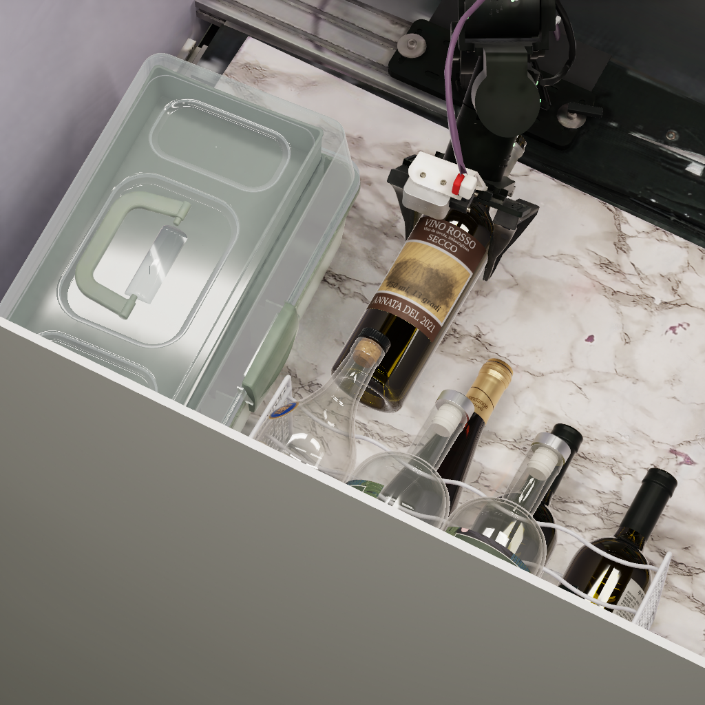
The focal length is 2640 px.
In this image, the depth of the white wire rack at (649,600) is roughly 2.22 metres.
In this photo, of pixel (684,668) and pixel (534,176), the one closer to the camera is pixel (684,668).
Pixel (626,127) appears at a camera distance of 2.58 metres.
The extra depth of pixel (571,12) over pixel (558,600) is 1.27 metres.
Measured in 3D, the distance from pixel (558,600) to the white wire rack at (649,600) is 0.86 metres.
